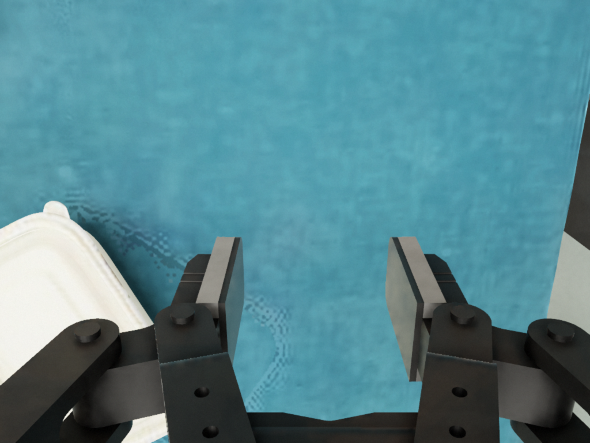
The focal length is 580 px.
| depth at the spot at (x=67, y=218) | 38.4 centimetres |
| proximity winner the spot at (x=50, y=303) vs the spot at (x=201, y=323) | the spot at (x=201, y=323) |
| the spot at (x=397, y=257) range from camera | 15.2 centimetres |
